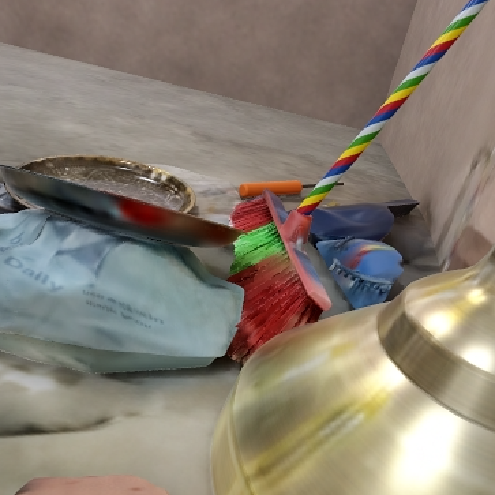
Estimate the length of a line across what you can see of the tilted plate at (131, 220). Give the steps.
Physical size ~ 22.3 cm
Edges: (4, 181), (231, 243)
Size in the image = sqrt((231 - 4)**2 + (243 - 181)**2) = 235 px
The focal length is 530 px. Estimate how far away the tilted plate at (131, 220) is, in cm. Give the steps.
Distance = focal length * physical size / size in the image = 530 * 22.3 / 235 = 50.3 cm
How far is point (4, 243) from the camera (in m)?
0.50
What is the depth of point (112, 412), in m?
0.43
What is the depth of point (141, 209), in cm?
46.1
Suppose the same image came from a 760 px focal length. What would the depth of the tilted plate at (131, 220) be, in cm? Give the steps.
Distance = focal length * physical size / size in the image = 760 * 22.3 / 235 = 72.1 cm
